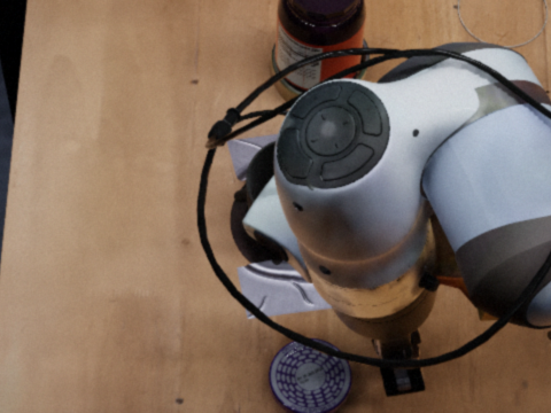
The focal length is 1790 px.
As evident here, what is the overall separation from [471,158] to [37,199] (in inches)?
20.34

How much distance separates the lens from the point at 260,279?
4.719 ft

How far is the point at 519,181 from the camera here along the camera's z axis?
1039 mm

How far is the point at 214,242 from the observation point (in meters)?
1.453

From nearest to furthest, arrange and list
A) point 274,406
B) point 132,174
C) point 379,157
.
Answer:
point 379,157 < point 274,406 < point 132,174

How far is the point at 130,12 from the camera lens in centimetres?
155.9

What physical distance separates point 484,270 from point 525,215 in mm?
40

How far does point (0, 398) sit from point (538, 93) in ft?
1.720

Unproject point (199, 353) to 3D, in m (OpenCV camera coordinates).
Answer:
(-0.060, 0.116, 1.406)

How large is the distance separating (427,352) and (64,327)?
0.287 meters

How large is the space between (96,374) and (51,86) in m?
0.269

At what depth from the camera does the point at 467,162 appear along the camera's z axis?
1057 mm

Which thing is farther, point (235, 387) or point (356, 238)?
point (235, 387)

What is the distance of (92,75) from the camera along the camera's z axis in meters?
1.527

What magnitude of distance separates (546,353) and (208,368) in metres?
0.268

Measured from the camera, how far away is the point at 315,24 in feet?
4.653

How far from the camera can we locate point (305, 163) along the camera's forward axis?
1.041m

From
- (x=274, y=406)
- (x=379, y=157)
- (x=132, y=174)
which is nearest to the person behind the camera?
(x=379, y=157)

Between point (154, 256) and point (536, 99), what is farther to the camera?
point (154, 256)

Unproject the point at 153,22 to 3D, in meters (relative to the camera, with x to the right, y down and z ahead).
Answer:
(-0.106, -0.160, 1.554)

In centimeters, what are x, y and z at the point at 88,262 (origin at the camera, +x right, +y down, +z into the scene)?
(-15.0, 4.5, 144.2)

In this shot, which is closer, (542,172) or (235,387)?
(542,172)

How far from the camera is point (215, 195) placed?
1.474 m
